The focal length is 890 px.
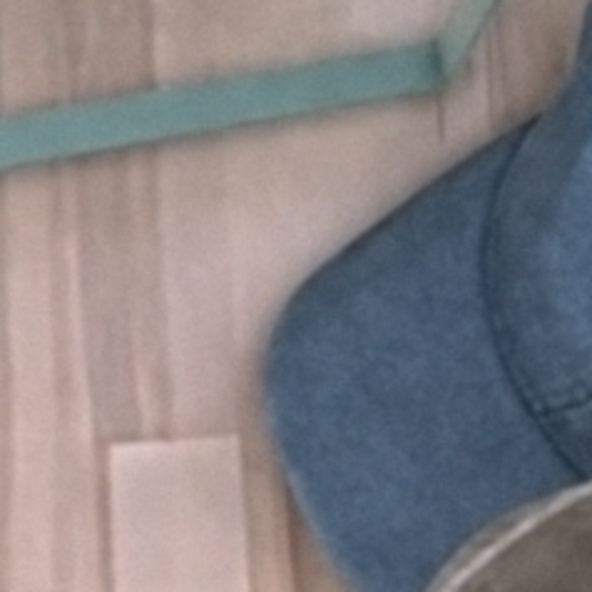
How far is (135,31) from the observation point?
0.975 feet

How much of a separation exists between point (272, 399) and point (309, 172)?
0.251 ft

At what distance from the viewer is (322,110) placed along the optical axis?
11.57 inches

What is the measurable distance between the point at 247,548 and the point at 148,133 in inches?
5.33

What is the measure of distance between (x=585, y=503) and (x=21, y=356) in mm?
200

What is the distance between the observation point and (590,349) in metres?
0.22

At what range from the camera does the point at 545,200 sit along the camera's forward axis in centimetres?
23.0

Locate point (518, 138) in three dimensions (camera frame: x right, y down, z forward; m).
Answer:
(0.069, -0.048, 0.277)

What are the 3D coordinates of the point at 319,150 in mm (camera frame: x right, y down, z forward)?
(8, -47, 295)

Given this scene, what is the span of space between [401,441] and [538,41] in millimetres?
145

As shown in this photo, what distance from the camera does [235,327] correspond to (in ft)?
0.95

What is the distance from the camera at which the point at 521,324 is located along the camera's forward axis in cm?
23.5

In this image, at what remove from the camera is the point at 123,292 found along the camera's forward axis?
11.38 inches

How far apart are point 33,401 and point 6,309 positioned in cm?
3.0

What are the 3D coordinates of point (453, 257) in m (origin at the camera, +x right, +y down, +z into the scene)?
(0.046, -0.011, 0.258)

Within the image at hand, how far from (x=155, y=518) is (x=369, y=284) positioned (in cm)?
10.1

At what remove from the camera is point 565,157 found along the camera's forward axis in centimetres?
22.9

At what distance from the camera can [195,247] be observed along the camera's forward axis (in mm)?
291
